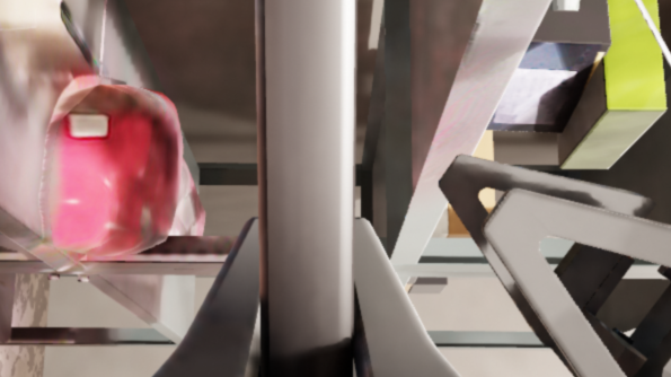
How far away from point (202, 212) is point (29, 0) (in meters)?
0.78

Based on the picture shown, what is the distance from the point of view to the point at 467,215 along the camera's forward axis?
361 millimetres

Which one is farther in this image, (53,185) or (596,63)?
(53,185)

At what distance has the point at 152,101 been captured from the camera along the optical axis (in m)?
1.04

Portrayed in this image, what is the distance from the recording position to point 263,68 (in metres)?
0.10

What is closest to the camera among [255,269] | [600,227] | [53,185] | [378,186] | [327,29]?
[327,29]

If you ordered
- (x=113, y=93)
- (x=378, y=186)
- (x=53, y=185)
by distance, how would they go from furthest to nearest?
(x=378, y=186), (x=113, y=93), (x=53, y=185)

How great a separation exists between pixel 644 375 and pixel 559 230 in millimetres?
47

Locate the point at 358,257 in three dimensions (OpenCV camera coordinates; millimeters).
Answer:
(3, 9, 123)

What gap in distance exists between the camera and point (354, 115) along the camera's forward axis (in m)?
0.10

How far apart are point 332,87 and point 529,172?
271 millimetres

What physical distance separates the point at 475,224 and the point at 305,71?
10.63 inches

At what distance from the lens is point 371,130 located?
1834 millimetres

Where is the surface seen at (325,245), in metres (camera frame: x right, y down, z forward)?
(-0.001, 0.006, 0.103)

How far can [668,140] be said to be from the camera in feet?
5.15

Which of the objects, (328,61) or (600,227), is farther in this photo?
(600,227)

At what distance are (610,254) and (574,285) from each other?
0.058 ft

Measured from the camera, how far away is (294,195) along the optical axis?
0.10m

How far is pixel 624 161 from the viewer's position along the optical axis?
5.894 ft

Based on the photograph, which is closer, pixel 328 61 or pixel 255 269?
pixel 328 61

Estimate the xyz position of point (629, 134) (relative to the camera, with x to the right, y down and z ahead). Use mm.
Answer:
(187, -34, 617)

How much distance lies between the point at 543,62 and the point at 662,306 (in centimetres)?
26.0

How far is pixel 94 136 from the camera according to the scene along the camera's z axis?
0.95 meters
